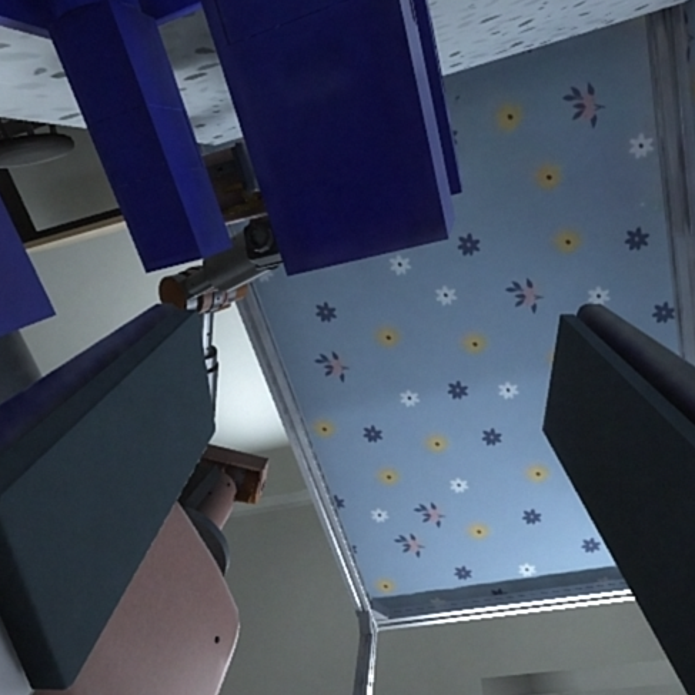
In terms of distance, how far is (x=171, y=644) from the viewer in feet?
1.800

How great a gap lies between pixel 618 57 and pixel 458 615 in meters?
1.123

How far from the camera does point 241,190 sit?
32.9 cm

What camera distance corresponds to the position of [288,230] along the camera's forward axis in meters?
0.087

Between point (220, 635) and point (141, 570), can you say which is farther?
point (220, 635)

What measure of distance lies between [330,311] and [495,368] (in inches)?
13.04

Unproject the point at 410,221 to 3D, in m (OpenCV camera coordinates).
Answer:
(0.011, -0.021, 0.082)

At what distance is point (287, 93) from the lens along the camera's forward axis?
79 millimetres

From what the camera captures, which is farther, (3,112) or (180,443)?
(3,112)

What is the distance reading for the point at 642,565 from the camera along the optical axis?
0.048 m

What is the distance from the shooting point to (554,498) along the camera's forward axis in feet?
3.283

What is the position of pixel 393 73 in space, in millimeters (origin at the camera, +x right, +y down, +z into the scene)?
(7, -42, 75)

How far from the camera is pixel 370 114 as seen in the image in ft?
0.254

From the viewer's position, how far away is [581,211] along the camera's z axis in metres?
0.811

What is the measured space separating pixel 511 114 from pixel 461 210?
16.3 centimetres

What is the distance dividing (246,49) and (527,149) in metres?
0.825

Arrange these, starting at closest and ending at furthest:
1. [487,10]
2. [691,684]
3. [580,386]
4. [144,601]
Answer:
1. [691,684]
2. [580,386]
3. [487,10]
4. [144,601]
